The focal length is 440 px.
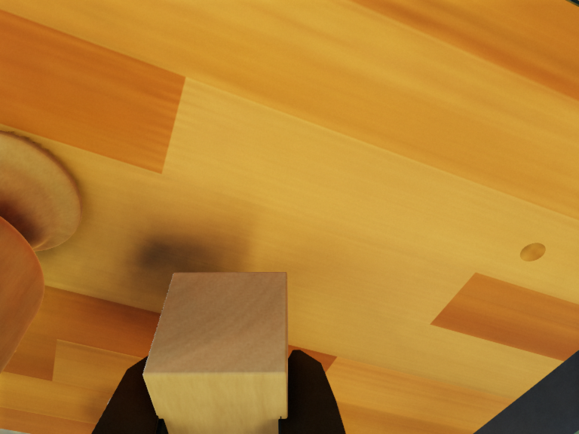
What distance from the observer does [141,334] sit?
170 mm

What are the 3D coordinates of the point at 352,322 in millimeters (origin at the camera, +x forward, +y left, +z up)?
(166, -24, -40)

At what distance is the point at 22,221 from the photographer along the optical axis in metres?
0.117

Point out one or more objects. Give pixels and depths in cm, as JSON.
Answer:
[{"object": "wooden block", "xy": [193, 368], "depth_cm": 8.8}]

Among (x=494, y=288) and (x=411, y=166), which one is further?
(x=494, y=288)

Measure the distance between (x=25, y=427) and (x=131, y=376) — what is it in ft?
0.506

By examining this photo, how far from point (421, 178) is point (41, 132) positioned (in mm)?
106

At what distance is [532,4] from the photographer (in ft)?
0.330

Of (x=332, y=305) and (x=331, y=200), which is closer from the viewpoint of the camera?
(x=331, y=200)

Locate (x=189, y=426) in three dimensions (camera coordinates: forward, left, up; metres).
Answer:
(0.099, 0.022, -0.047)

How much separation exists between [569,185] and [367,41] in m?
0.076

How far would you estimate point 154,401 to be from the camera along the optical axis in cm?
9.3

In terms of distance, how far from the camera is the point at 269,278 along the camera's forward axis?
10.8 cm

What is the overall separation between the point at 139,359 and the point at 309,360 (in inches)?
3.93

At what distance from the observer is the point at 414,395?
195mm

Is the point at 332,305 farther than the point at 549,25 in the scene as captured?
Yes

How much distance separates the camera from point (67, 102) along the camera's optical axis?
0.114 meters

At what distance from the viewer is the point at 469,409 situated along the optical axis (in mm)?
202
